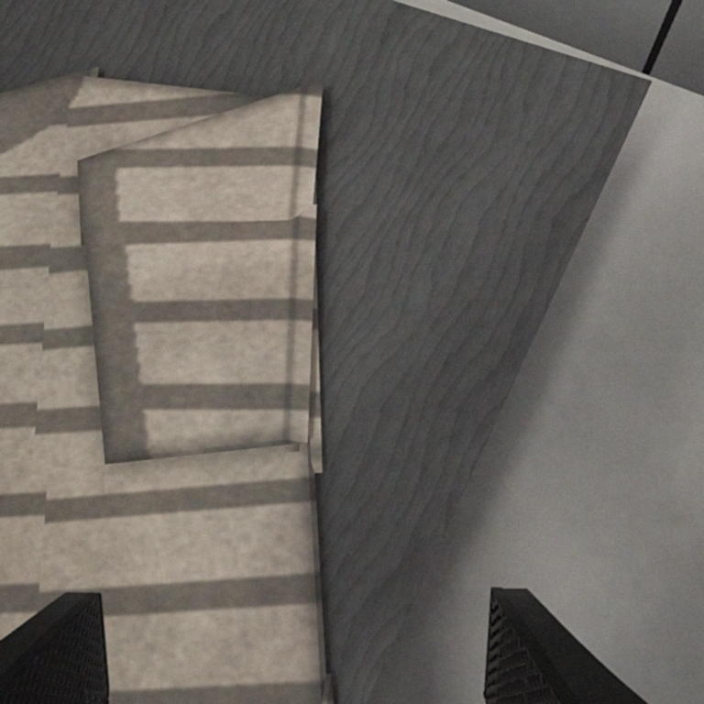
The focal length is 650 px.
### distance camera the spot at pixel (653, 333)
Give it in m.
0.284 m

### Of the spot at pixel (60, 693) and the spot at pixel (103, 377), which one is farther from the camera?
the spot at pixel (103, 377)

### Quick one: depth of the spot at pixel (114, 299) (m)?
0.201 m

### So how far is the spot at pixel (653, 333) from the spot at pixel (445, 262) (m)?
0.135 m

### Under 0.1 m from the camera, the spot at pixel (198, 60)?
no

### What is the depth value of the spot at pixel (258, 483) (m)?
0.185 m

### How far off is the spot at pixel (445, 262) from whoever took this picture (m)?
0.198 m

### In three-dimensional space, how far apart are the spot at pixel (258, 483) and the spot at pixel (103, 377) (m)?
0.057 m

